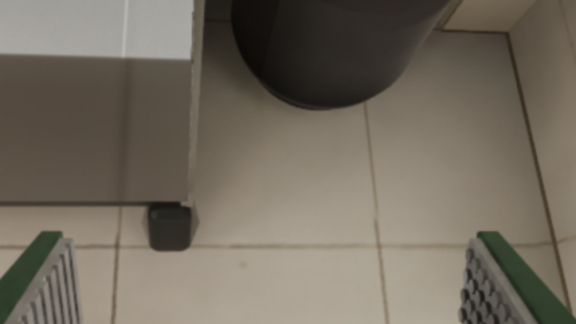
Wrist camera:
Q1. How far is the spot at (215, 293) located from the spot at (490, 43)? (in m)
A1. ~0.801 metres

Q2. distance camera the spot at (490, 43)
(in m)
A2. ~1.335 metres

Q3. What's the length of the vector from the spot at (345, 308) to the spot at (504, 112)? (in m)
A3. ~0.539 metres

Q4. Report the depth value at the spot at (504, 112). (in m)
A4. ~1.277 metres

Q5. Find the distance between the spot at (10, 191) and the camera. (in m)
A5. ~0.835 metres

